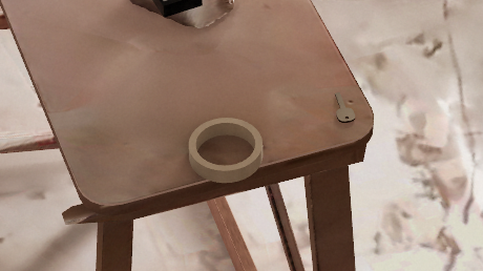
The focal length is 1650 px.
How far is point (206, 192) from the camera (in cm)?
210.1
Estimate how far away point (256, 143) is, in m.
2.06
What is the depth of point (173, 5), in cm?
212.8
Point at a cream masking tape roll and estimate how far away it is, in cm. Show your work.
Location: (197, 138)
Opposite edges: (189, 150), (262, 150)
Size in pixels = 262 - 189 = 73 px
Actual size ≈ 9.1 cm
Distance from the camera = focal length * actual size / size in pixels = 1650 * 9.1 / 73 = 205.7 cm
